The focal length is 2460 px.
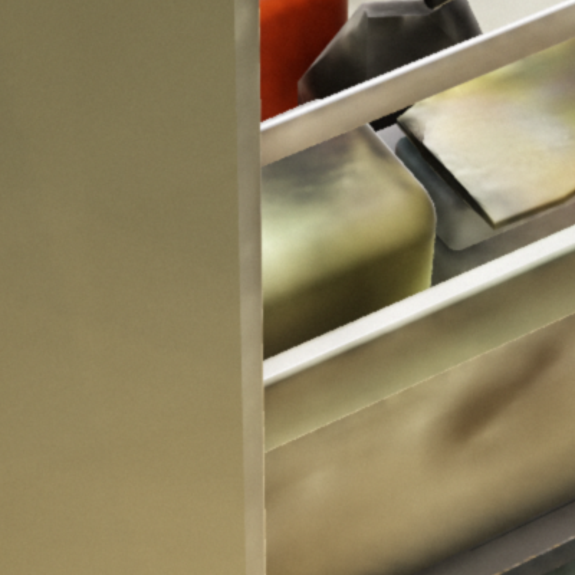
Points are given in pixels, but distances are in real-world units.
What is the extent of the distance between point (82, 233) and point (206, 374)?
65mm

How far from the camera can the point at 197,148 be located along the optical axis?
0.499 meters

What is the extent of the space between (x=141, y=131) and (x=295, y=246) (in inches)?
8.31

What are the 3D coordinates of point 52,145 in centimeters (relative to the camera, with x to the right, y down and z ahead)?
(-4.6, -2.7, 47.6)

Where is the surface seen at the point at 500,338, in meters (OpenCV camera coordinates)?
(0.057, 0.014, 0.655)

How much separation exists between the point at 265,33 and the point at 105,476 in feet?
0.949

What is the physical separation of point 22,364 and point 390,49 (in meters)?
0.289

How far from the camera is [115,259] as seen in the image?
0.508 meters

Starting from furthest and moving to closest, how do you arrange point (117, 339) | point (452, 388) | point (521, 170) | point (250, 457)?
point (521, 170) > point (452, 388) > point (250, 457) > point (117, 339)

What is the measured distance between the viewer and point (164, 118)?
48.8 cm

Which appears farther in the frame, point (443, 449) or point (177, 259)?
point (443, 449)

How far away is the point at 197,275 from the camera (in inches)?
20.71

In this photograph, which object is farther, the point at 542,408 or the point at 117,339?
the point at 542,408

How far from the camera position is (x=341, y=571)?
700 millimetres

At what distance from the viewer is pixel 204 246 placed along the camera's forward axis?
52.1 centimetres

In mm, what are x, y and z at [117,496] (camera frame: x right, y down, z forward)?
(-39, 48, 564)

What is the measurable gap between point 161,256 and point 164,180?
0.022m

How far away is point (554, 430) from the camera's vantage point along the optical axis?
710 mm

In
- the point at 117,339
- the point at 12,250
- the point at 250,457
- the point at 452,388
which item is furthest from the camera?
the point at 452,388

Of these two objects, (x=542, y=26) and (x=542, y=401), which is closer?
(x=542, y=26)

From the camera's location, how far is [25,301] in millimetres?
502

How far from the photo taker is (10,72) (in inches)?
18.02

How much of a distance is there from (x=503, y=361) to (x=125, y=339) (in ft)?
0.565
